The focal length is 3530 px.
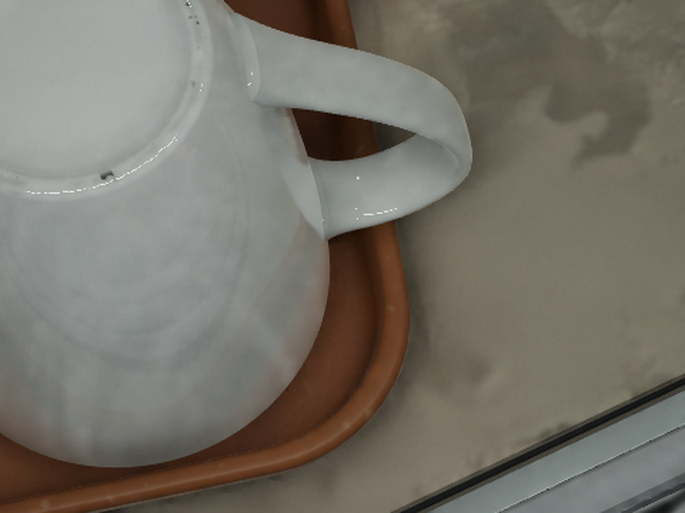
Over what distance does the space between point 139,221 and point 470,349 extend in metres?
0.115

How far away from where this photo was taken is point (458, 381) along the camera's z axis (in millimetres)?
717

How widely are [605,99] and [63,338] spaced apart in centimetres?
14.8

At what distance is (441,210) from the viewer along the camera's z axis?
2.401 ft

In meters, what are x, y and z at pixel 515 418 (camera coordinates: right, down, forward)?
(0.035, 0.033, 0.714)

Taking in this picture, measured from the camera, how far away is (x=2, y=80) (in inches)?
24.81

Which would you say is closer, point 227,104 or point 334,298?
point 227,104

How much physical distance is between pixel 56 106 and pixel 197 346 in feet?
0.202

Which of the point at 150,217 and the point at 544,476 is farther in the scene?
the point at 544,476

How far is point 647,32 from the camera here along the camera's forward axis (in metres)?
0.747

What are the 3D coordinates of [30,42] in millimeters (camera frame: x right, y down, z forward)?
(-56, -39, 633)

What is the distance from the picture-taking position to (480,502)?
0.720m

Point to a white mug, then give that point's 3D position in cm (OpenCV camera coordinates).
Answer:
[140, 275], at (-3.6, 0.3, 63.6)

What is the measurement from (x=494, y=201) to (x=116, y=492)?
103mm

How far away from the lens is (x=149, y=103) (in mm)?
626

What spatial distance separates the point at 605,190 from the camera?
2.404 ft

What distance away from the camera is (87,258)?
0.630 meters

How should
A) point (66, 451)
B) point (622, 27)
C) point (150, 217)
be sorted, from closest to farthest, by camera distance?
point (150, 217), point (66, 451), point (622, 27)
